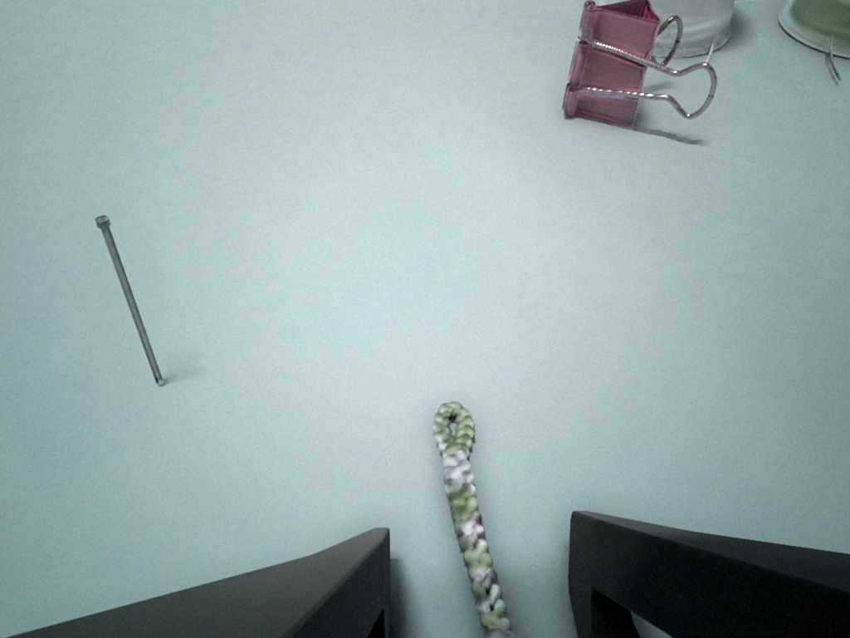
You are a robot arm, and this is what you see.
the pink binder clip located at [614, 86] left-right offset from the jaws: right by 2 inches
tool-frame up/down offset to the steel pin located at [109, 242]: up by 2 inches
TCP correction for point [741, 432]: right by 2 inches, up by 1 inch
L/R offset from the gripper to point [2, 267]: left by 4 inches
left or right from the gripper to the steel pin located at [109, 242]: left
point [659, 446] left/right of gripper: right
fingertips to the pink binder clip located at [614, 86] along approach axis: 4 inches
